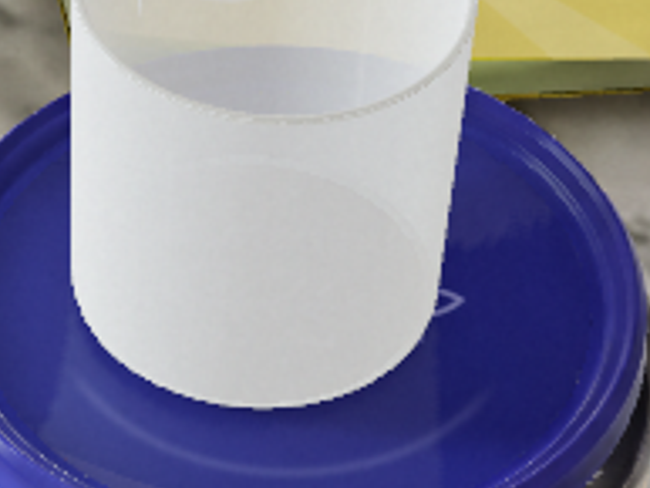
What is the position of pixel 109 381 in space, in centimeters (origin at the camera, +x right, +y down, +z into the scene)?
(-2.5, 1.6, 64.7)

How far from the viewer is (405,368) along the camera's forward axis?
65.0 centimetres

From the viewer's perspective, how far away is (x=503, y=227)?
66.8cm

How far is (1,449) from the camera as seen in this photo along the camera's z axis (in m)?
0.634

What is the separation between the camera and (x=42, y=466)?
2.077 ft

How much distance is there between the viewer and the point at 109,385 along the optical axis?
646 millimetres

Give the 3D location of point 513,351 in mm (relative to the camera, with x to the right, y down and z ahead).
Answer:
(22, 13, 653)

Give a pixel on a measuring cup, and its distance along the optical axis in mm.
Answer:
(301,200), 618 mm

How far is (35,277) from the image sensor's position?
65.8cm

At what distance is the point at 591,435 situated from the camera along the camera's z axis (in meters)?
0.640

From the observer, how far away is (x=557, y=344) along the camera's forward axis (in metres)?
0.654

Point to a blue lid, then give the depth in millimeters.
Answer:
[213, 472], 637 millimeters
